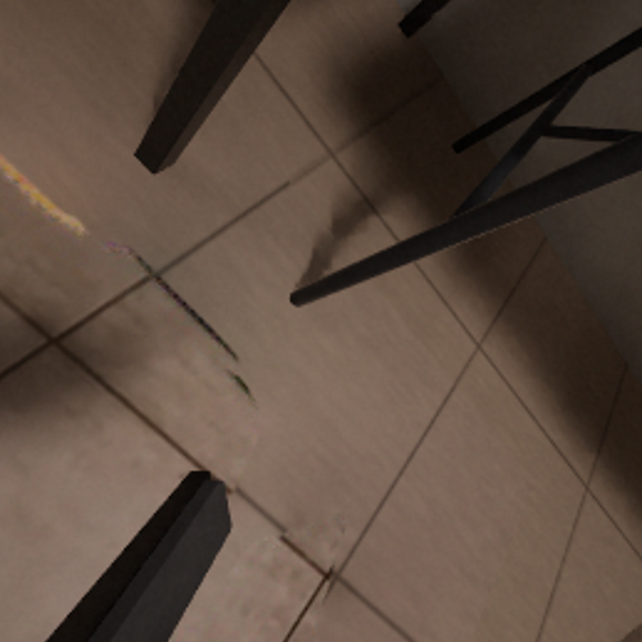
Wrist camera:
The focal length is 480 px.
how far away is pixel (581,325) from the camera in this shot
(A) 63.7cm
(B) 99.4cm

(B)

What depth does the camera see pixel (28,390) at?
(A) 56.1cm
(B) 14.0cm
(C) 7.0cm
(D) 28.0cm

(A)

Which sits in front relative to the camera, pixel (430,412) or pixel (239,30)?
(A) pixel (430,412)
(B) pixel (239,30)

(B)

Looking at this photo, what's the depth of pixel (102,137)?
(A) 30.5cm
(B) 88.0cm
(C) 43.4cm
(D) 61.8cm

(D)

